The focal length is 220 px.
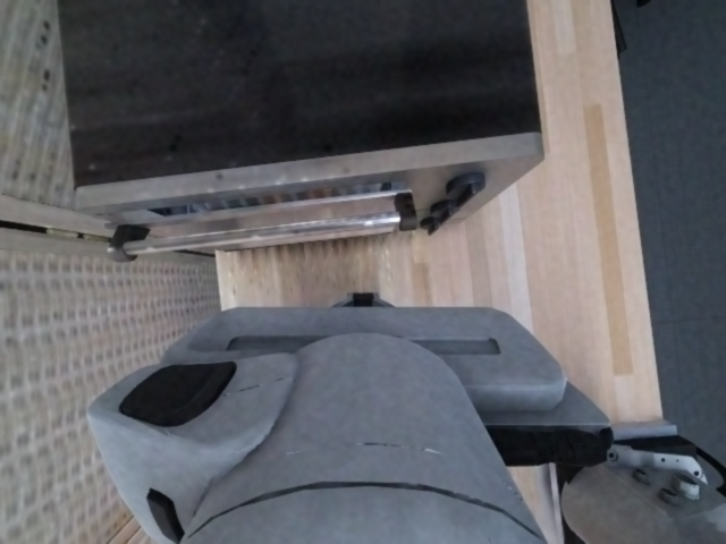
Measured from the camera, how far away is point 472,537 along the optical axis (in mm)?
34

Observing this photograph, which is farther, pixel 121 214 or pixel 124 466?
pixel 121 214

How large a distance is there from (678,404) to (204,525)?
2085 mm

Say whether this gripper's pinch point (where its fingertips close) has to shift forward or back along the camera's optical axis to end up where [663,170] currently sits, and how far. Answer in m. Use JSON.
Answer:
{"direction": "forward", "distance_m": 0.934}

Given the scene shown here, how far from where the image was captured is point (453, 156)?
182 millimetres

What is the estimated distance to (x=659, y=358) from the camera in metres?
1.14

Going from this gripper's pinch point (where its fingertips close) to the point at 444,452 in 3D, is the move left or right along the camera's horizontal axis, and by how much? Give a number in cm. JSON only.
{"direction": "right", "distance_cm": 1.6}

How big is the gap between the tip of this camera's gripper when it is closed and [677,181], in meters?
1.94

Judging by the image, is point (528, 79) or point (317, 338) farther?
point (528, 79)

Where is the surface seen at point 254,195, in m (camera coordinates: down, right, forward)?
(-0.069, -0.098, 0.200)

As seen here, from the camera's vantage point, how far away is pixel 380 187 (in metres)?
0.28

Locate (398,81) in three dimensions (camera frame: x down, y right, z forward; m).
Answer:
(-0.159, 0.030, 0.183)

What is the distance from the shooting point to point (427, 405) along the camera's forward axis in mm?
55

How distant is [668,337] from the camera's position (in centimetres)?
113.9

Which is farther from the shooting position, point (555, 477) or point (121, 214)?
point (555, 477)

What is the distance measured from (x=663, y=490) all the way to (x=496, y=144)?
1.690 feet

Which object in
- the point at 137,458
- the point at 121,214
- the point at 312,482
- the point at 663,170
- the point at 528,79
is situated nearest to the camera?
the point at 312,482

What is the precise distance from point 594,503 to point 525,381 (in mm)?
460

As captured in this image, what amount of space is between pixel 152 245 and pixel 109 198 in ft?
0.17

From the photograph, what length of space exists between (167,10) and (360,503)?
343 mm

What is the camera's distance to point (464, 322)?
0.14m

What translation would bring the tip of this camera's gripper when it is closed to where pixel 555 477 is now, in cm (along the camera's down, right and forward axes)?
(32.7, 33.0, 16.6)

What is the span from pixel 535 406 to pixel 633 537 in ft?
1.42

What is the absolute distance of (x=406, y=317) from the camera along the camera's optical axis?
0.466 ft

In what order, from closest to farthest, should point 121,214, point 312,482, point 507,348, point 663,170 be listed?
point 312,482, point 507,348, point 121,214, point 663,170

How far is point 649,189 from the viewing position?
45.13 inches

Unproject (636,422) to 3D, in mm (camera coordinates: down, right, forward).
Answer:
(263, 479, 386)
